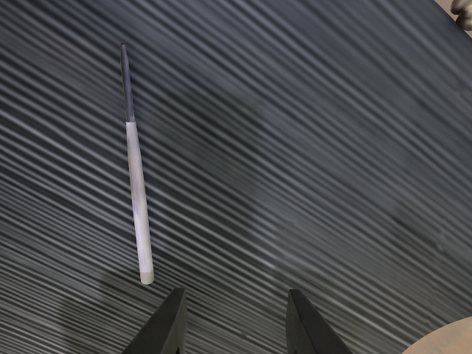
The spot at column 391, row 251 right of the gripper? Yep
Please check if the fingers are aligned to the spot at column 313, row 228 within 0.013 m. Nope
If the jaws kept going straight ahead, would they pass within 0.04 m of the spot at column 408, row 34? Nope
How far must you still advance to be level with the spot at column 391, row 251? A rough figure will do. 0.02 m in the pointing direction.
